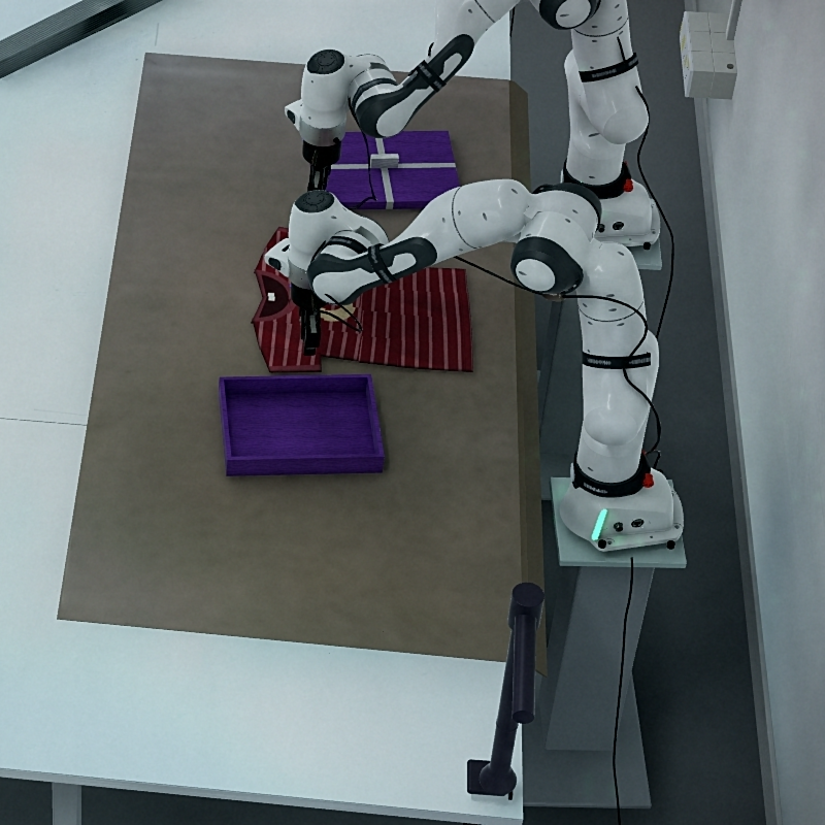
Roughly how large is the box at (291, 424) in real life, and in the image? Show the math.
Physical size ~ 28.8 cm
Opposite edges: (221, 426), (379, 423)
Size in the image = sqrt((379 - 221)**2 + (426 - 423)**2) = 158 px
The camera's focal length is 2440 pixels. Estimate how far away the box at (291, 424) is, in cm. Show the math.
Depth = focal length * physical size / size in the image = 2440 * 28.8 / 158 = 444.8 cm
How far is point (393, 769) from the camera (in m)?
3.972
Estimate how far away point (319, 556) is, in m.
4.288
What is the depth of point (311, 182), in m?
4.653
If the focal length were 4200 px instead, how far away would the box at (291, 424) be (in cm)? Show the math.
Depth = focal length * physical size / size in the image = 4200 * 28.8 / 158 = 765.6 cm
